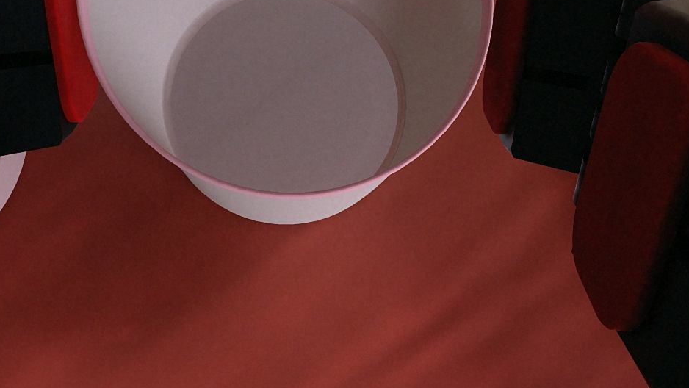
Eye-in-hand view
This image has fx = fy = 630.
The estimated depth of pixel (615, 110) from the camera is 8.6 cm.
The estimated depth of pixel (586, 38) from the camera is 12.5 cm.
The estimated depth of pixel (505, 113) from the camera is 13.9 cm.
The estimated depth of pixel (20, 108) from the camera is 12.6 cm.
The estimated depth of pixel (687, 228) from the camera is 6.9 cm.
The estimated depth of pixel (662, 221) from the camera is 7.0 cm.
